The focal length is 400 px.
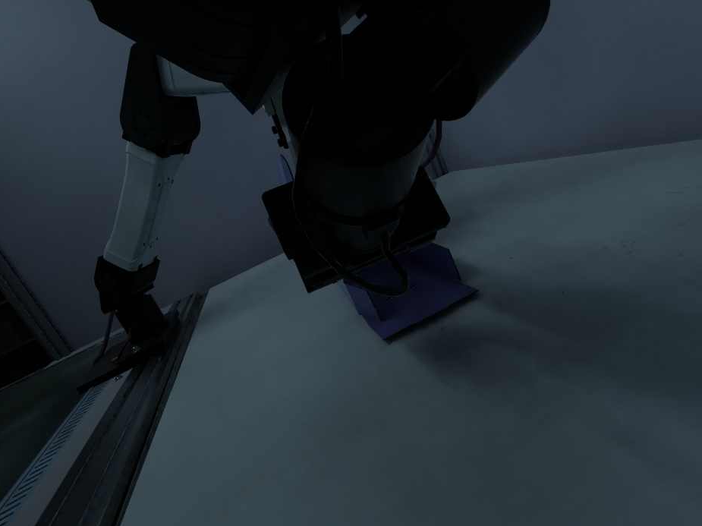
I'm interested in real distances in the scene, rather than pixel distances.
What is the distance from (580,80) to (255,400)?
26.18 inches

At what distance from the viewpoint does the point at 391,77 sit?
14.5cm

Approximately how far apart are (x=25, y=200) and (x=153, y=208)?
51.0 centimetres

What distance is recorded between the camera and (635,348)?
0.714ft

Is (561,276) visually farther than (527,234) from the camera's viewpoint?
No

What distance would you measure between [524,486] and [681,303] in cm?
15.6

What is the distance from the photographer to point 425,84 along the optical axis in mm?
146

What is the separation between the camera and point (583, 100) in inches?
25.16

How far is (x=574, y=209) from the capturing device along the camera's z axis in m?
0.451

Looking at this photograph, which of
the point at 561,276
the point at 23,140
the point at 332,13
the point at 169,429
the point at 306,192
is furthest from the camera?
the point at 23,140

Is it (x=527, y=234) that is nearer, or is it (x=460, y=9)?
(x=460, y=9)

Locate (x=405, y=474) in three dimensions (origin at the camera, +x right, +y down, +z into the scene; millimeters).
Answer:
(28, 109, 206)

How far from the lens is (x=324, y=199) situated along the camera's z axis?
179mm

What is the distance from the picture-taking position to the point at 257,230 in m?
1.034

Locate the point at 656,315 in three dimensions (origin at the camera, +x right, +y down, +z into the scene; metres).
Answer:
(0.182, 0.031, 0.234)

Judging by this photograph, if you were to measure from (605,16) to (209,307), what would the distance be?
794 mm

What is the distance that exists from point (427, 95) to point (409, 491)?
0.592 feet

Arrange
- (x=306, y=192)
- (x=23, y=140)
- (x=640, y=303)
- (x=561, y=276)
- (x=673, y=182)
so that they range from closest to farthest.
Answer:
(x=306, y=192)
(x=640, y=303)
(x=561, y=276)
(x=673, y=182)
(x=23, y=140)

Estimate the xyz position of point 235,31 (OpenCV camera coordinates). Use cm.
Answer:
(-3.7, -7.5, 13.2)

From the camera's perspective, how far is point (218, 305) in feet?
2.517

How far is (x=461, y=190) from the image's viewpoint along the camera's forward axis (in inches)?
31.66

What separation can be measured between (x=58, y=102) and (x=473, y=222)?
2.989 feet

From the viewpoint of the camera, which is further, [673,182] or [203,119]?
[203,119]
